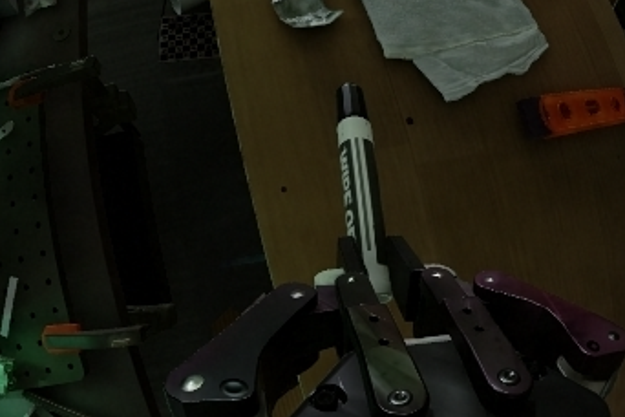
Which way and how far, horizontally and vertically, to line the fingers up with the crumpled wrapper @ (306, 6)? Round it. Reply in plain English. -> Lining the jaws up with the crumpled wrapper @ (306, 6) requires a translation of 1 in to the left and 6 in up.
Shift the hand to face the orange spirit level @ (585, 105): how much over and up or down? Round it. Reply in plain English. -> For the TCP to aim directly at the orange spirit level @ (585, 105), the required in-plane correction is 13 in to the right and 3 in up.
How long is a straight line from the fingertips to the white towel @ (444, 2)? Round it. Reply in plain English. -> From the end effector fingertips to the white towel @ (444, 2) it is 13 in.
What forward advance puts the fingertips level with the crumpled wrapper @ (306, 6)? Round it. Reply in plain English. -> The along-axis distance from the fingertips to the crumpled wrapper @ (306, 6) works out to 9 in.
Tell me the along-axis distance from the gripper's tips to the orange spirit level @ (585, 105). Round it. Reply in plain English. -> The gripper's remaining advance to be level with the orange spirit level @ (585, 105) is 9 in.
